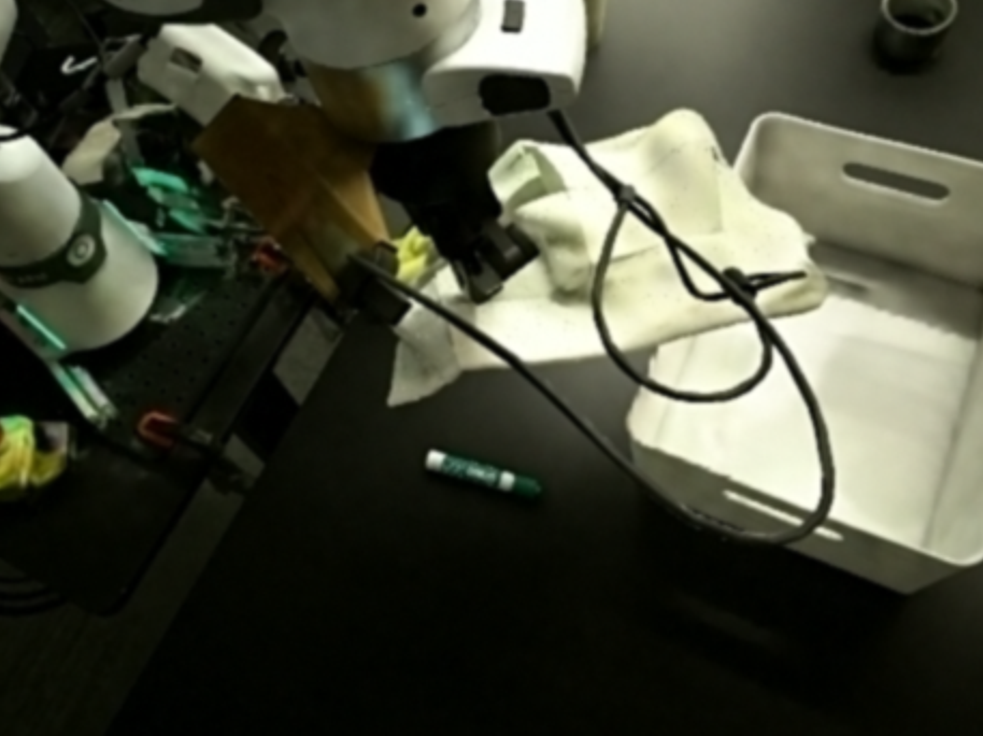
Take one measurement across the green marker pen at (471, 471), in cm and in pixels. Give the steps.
Physical size ~ 9.0 cm
Edges: (428, 459), (511, 482)
Size in the image = sqrt((511 - 428)**2 + (482 - 459)**2) = 86 px
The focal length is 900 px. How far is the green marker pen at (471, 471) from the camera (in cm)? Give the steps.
Distance from the camera = focal length * physical size / size in the image = 900 * 9.0 / 86 = 94.2 cm
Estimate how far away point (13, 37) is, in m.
1.195
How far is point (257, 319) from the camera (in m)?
1.013
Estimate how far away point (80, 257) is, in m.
0.879
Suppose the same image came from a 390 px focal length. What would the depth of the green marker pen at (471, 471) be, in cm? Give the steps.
Distance from the camera = focal length * physical size / size in the image = 390 * 9.0 / 86 = 40.8 cm
